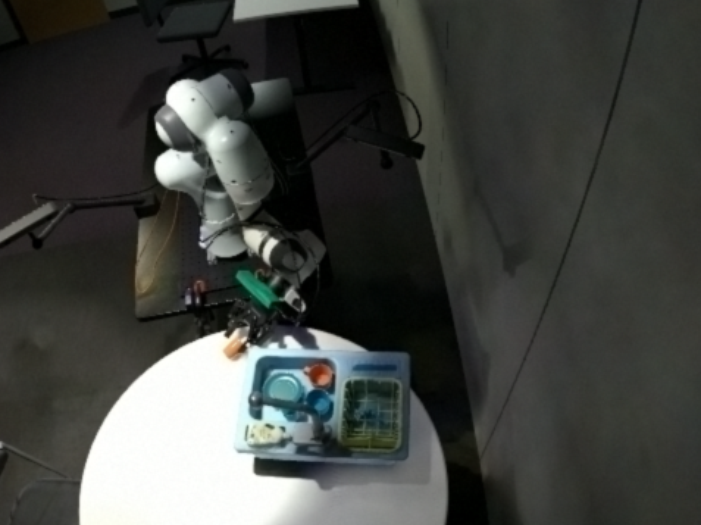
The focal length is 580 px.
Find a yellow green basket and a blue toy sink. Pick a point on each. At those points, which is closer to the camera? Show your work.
Yellow green basket: at (356, 441), depth: about 126.7 cm
Blue toy sink: at (259, 362), depth: about 140.6 cm
Depths: 126.7 < 140.6
Answer: yellow green basket
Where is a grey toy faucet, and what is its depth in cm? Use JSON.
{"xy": [322, 433], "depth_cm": 123.2}
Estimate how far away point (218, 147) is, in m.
1.091
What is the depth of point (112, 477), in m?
1.396
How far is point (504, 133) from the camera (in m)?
1.485
